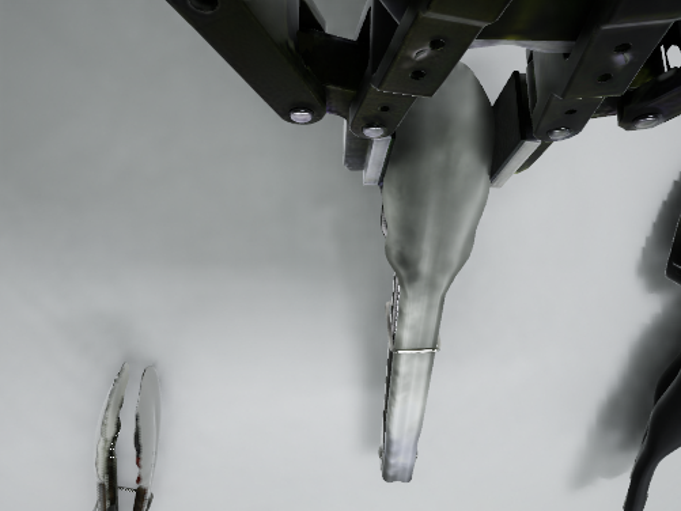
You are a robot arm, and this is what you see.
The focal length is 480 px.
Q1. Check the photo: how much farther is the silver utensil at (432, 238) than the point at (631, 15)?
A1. 9.0 centimeters

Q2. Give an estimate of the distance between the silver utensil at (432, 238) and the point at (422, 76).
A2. 7.7 centimeters

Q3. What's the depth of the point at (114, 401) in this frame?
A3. 25.3 centimeters

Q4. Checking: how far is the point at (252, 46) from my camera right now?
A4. 9.1 centimeters

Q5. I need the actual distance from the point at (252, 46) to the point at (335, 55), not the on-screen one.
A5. 2.9 centimeters

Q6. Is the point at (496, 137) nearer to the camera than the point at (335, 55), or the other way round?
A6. the point at (335, 55)

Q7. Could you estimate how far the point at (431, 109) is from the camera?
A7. 14.3 centimeters

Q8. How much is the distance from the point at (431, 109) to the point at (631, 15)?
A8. 7.4 centimeters

